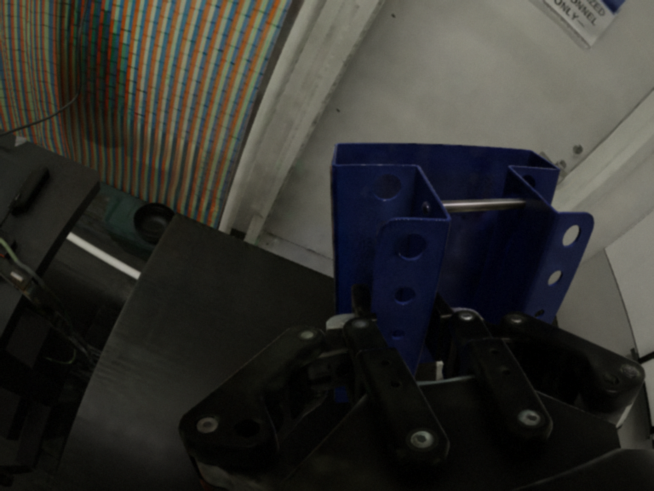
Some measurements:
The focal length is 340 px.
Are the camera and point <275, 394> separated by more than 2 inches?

Yes.

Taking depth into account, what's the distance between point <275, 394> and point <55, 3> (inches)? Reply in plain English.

Best guess: 47.8 inches.

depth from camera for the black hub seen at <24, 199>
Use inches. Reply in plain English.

It's about 12.0 inches away.

